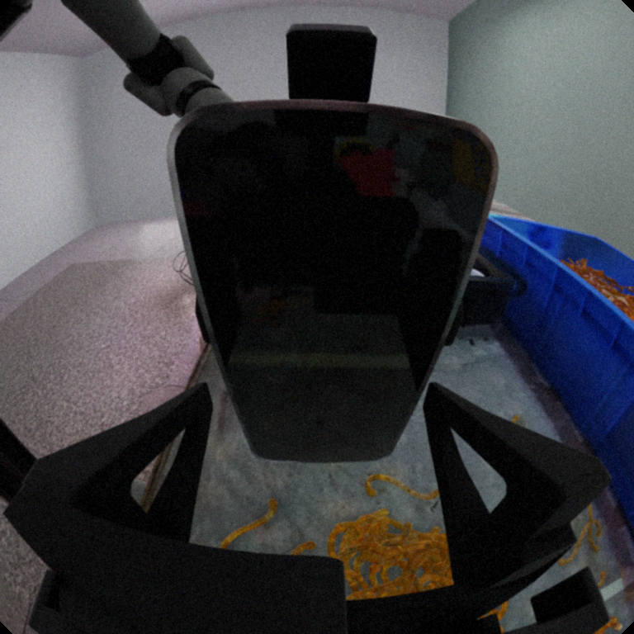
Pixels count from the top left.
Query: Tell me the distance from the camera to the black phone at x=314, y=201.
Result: approximately 6.5cm
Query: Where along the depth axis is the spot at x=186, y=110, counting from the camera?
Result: approximately 28.8cm
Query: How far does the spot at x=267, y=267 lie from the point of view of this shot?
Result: approximately 7.7cm
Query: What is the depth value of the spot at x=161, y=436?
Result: approximately 7.5cm
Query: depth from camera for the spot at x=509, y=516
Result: approximately 5.3cm
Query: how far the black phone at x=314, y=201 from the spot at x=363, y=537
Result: approximately 22.2cm
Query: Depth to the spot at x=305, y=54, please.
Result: approximately 10.2cm
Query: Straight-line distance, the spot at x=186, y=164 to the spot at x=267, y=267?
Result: approximately 3.3cm
